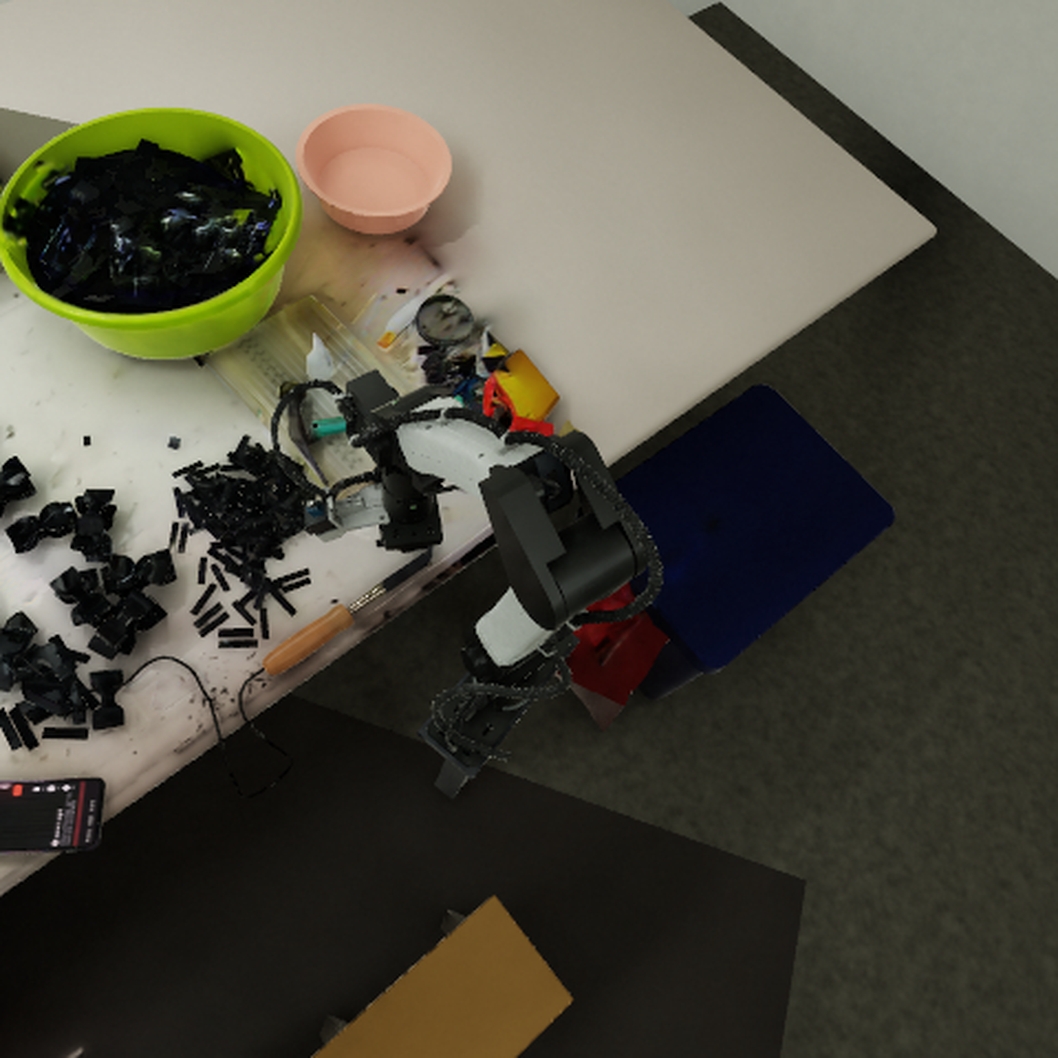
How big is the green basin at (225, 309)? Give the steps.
True size ≈ 37.5 cm
Opposite edges: (13, 174), (281, 275)
Apparent size = sqrt((281 - 13)^2 + (275 - 174)^2) = 286 px
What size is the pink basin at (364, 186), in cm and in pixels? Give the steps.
True size ≈ 21.3 cm
Opposite edges: (324, 114), (423, 213)
Apparent size = sqrt((423 - 324)^2 + (213 - 114)^2) = 140 px
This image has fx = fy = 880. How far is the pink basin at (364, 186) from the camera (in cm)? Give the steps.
Depth = focal length * true size / apparent size = 880 * 21.3 / 140 = 133.9 cm
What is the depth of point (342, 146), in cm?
134.2
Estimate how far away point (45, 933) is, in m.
1.466
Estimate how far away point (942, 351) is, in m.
2.280
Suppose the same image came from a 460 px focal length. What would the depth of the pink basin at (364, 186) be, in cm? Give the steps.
Depth = focal length * true size / apparent size = 460 * 21.3 / 140 = 70.0 cm
